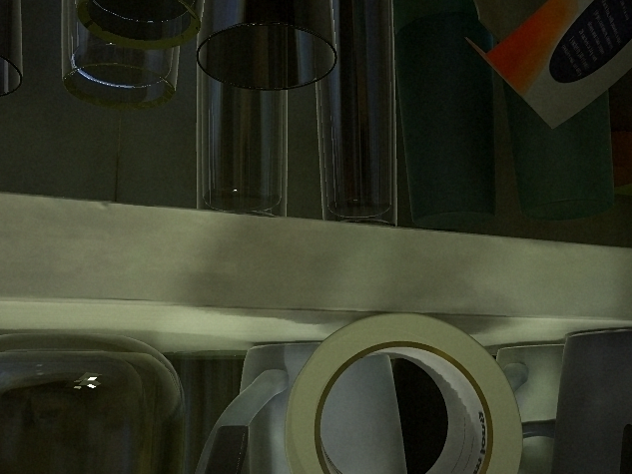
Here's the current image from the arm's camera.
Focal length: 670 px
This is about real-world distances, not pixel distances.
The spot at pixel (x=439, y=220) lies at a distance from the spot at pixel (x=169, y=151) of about 205 mm.
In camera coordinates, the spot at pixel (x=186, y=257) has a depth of 150 mm.
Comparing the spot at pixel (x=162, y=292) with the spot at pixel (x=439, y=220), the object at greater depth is the spot at pixel (x=439, y=220).
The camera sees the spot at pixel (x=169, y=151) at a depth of 485 mm.
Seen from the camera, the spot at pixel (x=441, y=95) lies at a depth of 488 mm.
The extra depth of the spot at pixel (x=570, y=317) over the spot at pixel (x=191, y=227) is 39 mm.
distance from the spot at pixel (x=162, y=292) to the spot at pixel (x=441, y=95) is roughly 382 mm
